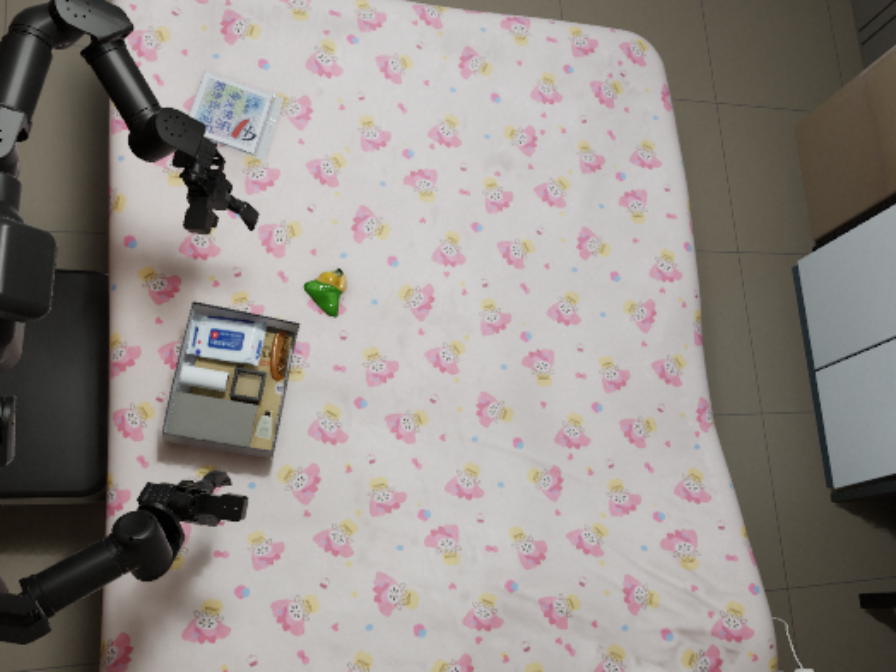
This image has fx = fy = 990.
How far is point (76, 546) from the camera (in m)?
2.664
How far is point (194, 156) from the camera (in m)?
1.904
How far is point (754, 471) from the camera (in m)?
3.427
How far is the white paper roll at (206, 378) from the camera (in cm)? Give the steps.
Real span ≈ 10.4 cm
Opposite edges: (181, 374), (228, 382)
Apparent span = √((228 - 181)² + (382 - 374)²) = 48 px
Distance from the camera = focal length × real span / apparent span = 990 × 10.4 / 48 = 214.5 cm
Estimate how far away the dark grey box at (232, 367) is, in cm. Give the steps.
Real span ≈ 31.9 cm
Opposite edges: (216, 449), (244, 311)
Apparent span = √((244 - 216)² + (449 - 311)²) = 141 px
Distance from the camera = focal length × real span / apparent span = 990 × 31.9 / 141 = 224.0 cm
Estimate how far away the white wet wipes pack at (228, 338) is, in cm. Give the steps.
Real span ≈ 16.3 cm
Opposite edges: (190, 334), (263, 343)
Apparent span = √((263 - 190)² + (343 - 334)²) = 74 px
Distance from the camera = focal length × real span / apparent span = 990 × 16.3 / 74 = 218.1 cm
